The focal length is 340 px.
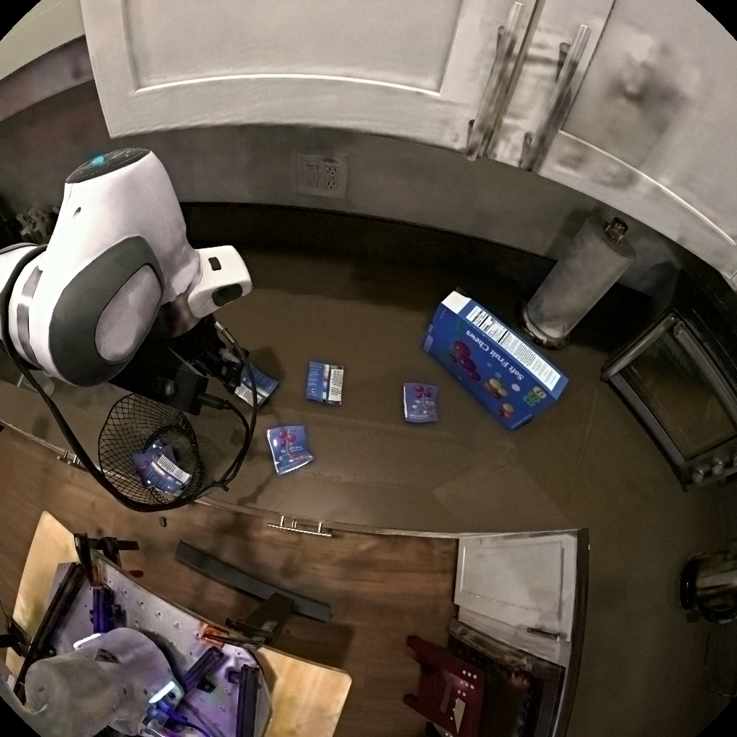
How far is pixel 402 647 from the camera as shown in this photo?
3.560 feet

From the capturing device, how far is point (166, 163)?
0.600 m

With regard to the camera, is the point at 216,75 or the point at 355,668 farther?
the point at 355,668

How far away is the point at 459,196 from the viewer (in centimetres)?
65.3

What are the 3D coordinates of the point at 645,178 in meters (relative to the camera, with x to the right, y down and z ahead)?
(0.309, -0.212, 0.247)

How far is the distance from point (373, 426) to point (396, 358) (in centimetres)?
15.3

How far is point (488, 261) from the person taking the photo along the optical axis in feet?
2.575

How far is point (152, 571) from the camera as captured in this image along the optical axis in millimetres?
1089

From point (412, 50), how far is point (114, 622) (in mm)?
893

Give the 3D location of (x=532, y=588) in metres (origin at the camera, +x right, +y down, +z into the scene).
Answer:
(0.424, 0.570, 0.681)

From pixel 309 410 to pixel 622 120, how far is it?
627 mm

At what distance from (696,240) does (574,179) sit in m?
0.224

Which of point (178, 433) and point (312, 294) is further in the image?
point (312, 294)

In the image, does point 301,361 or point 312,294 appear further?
point 312,294

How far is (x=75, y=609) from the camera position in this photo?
34.7cm

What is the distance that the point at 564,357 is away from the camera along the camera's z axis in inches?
29.11

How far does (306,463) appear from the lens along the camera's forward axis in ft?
1.822

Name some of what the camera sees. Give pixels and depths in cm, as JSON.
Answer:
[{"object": "waste basket", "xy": [193, 477], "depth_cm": 41.5}, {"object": "paper towel roll", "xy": [599, 262], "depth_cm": 52.3}, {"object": "maroon step stool", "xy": [459, 687], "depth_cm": 73.8}, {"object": "blue cardboard box", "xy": [480, 363], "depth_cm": 56.6}]
